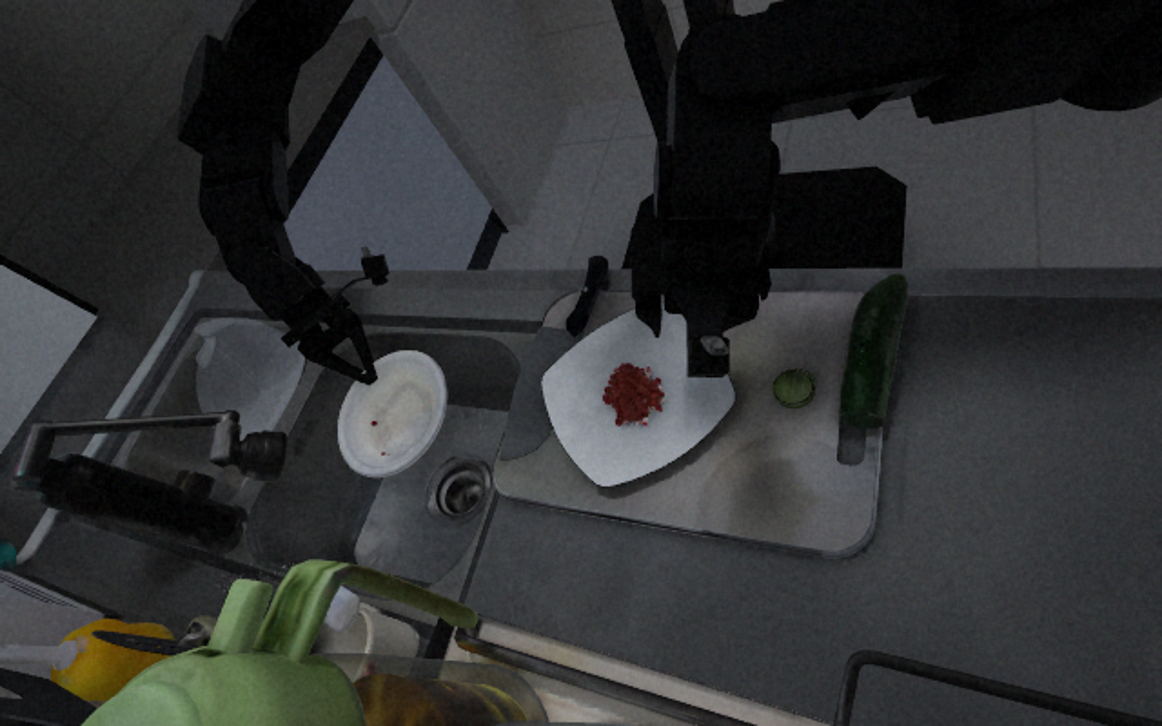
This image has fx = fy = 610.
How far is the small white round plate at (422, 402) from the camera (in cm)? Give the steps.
Real size ≈ 15.0 cm
Opposite edges: (345, 461), (439, 367)
Size in pixels = sqrt((439 - 345)^2 + (461 - 367)^2) = 133 px
Depth = focal length * real size / size in pixels = 610 * 15.0 / 133 = 68.8 cm
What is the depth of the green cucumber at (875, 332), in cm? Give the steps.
Real size ≈ 15.0 cm
Opposite edges: (857, 428), (886, 276)
Size in pixels = sqrt((886 - 857)^2 + (428 - 276)^2) = 155 px
Depth = focal length * real size / size in pixels = 610 * 15.0 / 155 = 59.0 cm
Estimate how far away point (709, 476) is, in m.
0.587
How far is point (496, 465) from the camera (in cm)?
68.3
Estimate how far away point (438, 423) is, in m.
0.657
